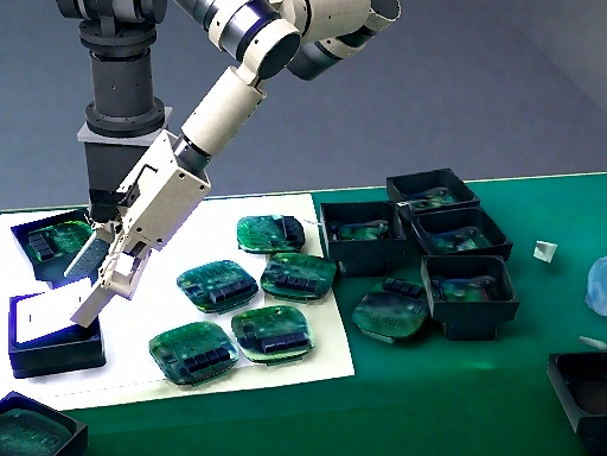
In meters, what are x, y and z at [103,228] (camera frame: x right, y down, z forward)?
(-0.200, 0.001, 0.903)

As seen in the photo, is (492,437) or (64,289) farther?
(64,289)

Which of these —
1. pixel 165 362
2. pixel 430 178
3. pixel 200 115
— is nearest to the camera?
pixel 200 115

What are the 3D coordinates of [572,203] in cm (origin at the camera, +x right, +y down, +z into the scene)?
(36.4, -3.3, 122.1)

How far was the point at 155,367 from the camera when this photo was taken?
91.8 cm

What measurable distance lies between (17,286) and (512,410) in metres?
0.562

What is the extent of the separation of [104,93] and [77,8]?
0.145 metres

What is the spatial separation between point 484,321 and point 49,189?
6.780 feet

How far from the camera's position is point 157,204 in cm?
81.7

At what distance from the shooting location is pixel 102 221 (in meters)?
0.848

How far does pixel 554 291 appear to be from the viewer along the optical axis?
41.30 inches

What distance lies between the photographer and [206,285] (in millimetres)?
1018

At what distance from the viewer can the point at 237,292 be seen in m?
1.001

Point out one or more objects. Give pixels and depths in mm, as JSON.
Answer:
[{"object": "black housing", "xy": [473, 311], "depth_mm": 948}, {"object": "green circuit board", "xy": [216, 285], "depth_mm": 1018}, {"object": "white insert", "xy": [48, 304], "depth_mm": 904}]

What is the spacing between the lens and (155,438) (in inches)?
33.04

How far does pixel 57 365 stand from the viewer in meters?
0.899

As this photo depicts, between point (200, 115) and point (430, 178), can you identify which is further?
point (430, 178)

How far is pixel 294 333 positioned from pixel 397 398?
132mm
